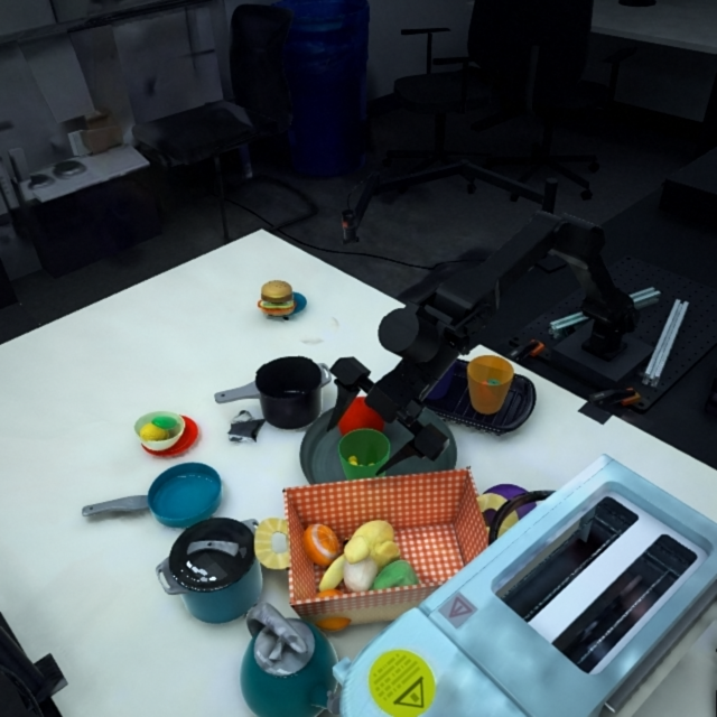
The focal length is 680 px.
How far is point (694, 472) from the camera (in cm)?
106.5
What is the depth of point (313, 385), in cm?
122.4
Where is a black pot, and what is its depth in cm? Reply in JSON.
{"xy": [298, 382], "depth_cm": 123.7}
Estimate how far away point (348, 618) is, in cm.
86.5
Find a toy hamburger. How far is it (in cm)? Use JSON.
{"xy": [276, 294], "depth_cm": 138.5}
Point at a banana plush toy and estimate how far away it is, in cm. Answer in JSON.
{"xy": [362, 562], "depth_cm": 88.4}
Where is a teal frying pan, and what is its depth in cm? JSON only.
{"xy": [193, 502], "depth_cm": 105.4}
